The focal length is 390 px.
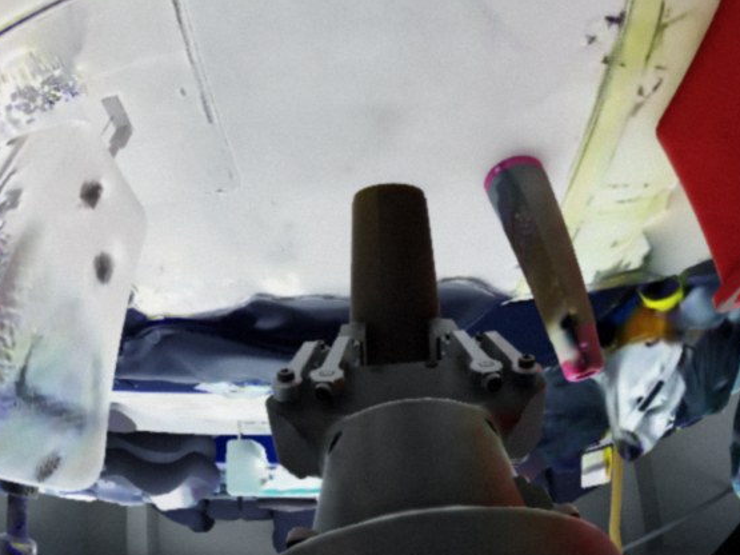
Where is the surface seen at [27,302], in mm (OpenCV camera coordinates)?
(-123, 10, 100)

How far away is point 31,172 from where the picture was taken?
0.12 meters

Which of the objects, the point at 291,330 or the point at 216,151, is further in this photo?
the point at 291,330

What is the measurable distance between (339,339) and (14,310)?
12.7 cm

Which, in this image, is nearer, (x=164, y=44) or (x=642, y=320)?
(x=164, y=44)

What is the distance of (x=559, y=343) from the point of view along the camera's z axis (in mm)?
219

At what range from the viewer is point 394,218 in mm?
208

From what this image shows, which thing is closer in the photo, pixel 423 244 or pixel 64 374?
pixel 64 374

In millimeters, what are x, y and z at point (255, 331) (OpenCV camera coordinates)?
(-134, 64, 437)

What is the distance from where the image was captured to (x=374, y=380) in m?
0.13

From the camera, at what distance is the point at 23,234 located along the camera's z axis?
0.336 feet

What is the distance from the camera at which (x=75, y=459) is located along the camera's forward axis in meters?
0.11

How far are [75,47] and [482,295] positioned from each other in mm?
450

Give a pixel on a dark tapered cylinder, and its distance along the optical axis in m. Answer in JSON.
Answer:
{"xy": [386, 239], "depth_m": 0.206}

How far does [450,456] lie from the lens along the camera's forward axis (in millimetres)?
68

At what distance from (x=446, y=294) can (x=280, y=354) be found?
0.20 m

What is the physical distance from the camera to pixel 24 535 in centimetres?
8.5

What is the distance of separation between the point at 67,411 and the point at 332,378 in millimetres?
111
